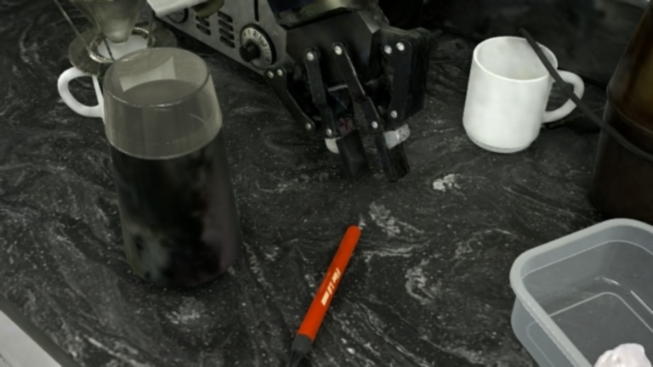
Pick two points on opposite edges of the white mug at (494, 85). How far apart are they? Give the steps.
True size ≈ 10.6 cm
Opposite edges: (472, 55), (535, 138)
Size in pixels = √((535 − 472)² + (138 − 55)²) = 104 px
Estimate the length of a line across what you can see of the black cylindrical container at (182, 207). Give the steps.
True size ≈ 9.0 cm
Opposite edges: (119, 217), (235, 199)
Size in pixels = √((235 − 119)² + (217 − 199)²) = 117 px
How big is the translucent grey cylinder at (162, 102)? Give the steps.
True size ≈ 7.8 cm
Opposite edges: (103, 111), (216, 95)
Size in pixels = √((216 − 103)² + (111 − 95)²) = 114 px
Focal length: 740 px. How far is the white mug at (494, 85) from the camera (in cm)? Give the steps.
Distance from the camera = focal length × true size ÷ size in pixels = 740 × 10.6 ÷ 104 = 75.4 cm
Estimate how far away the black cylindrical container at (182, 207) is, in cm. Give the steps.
Distance from the camera = focal length × true size ÷ size in pixels = 740 × 9.0 ÷ 117 = 56.9 cm
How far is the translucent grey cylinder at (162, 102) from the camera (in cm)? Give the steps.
Distance from the camera = focal length × true size ÷ size in pixels = 740 × 7.8 ÷ 114 = 50.6 cm
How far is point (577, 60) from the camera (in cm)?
82.3
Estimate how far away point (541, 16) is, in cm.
82.4
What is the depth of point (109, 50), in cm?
65.5
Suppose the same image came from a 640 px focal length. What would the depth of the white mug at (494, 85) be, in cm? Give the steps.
Distance from the camera = focal length × true size ÷ size in pixels = 640 × 10.6 ÷ 104 = 65.2 cm
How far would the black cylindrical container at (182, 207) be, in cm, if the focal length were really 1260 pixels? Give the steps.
Distance from the camera = focal length × true size ÷ size in pixels = 1260 × 9.0 ÷ 117 = 96.9 cm
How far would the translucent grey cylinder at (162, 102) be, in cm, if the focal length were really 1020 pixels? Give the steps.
Distance from the camera = focal length × true size ÷ size in pixels = 1020 × 7.8 ÷ 114 = 69.8 cm
